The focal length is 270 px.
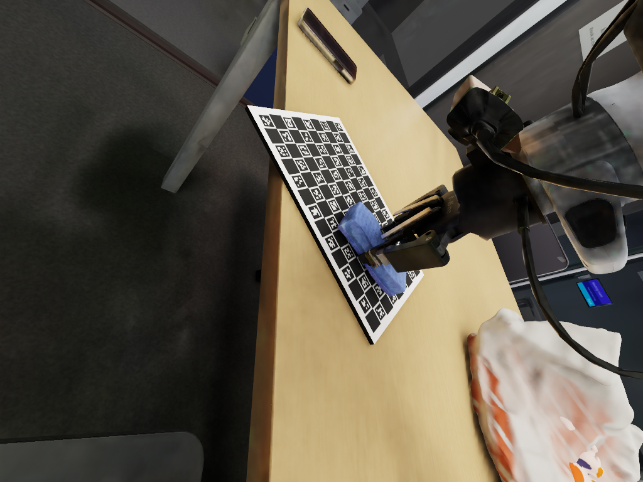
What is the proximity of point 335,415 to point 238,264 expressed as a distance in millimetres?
1215

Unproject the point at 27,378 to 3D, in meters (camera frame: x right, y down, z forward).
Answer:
(-0.829, 0.389, 0.763)

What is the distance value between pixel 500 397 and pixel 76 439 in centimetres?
48.9

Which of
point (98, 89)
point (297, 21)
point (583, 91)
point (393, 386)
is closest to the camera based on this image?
point (583, 91)

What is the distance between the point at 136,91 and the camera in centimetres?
134.6

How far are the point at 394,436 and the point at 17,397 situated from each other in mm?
1041

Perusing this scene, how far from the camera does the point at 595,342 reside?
1.265 feet

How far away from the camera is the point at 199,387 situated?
3.432 feet

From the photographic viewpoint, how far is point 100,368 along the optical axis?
34.40 inches

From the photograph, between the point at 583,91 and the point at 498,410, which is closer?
the point at 583,91

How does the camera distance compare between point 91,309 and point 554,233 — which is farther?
point 554,233

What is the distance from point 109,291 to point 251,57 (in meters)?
0.921

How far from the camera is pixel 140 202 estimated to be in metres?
1.157

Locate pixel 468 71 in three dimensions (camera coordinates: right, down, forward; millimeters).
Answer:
(928, -1075, 1710)

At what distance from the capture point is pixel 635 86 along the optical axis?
0.175 m

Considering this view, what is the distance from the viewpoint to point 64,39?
1198 millimetres

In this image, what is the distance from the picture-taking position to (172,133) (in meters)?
1.398
